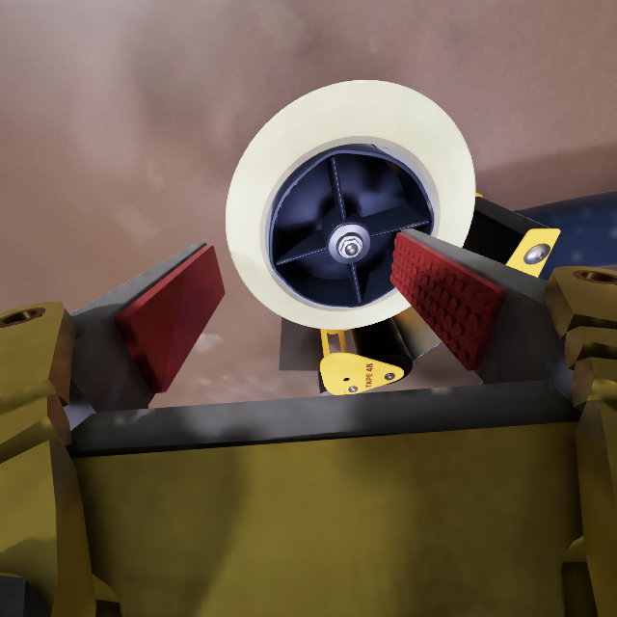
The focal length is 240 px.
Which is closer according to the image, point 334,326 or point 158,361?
point 158,361

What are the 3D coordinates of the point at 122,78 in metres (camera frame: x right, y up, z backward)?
(-0.099, 0.123, -0.130)

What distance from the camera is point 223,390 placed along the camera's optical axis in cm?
29.4

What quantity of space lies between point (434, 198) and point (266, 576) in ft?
0.388

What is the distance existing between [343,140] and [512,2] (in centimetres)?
11.8

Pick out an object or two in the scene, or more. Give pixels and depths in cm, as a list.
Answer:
- cream tape roll (442,145): 8.8 cm

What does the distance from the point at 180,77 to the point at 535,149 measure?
0.674 ft

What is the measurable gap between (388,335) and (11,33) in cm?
26.1

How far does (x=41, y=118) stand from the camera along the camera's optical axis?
14.1 centimetres

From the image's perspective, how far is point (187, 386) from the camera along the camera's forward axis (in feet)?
0.952

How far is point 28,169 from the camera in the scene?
0.515ft

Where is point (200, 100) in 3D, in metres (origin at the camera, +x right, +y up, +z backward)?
(-0.060, 0.115, -0.135)

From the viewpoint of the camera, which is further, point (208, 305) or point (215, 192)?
point (215, 192)

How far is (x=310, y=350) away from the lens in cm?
17.2

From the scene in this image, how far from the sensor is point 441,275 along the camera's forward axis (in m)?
0.066

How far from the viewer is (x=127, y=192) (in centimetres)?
16.4

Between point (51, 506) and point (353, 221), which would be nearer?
point (51, 506)

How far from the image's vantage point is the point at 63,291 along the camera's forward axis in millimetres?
213
